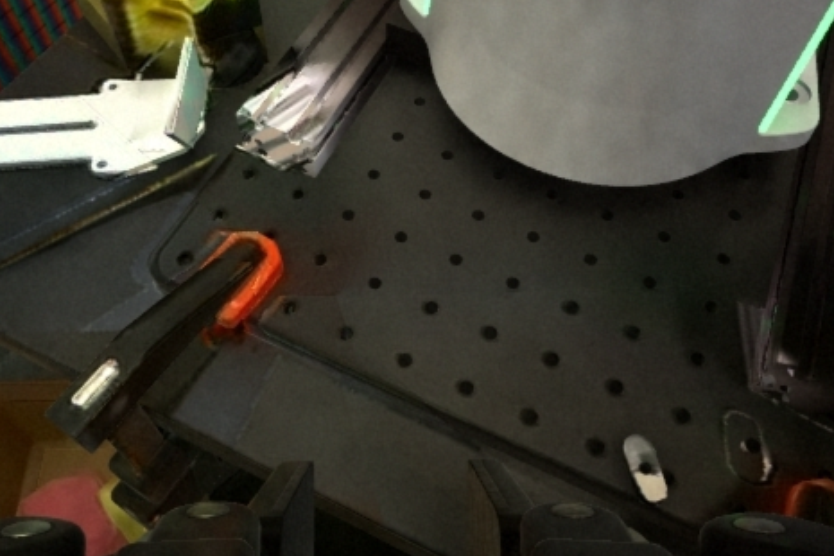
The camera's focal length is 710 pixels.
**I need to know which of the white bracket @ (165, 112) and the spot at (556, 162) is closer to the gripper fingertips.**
the spot at (556, 162)

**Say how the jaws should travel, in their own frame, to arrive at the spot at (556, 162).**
right 0.07 m, then up 0.09 m, then forward 0.14 m

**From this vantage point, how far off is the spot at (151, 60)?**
around 0.36 m

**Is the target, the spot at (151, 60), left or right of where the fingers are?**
left

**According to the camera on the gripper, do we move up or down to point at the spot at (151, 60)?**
up

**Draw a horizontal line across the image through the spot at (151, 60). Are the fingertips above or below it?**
below

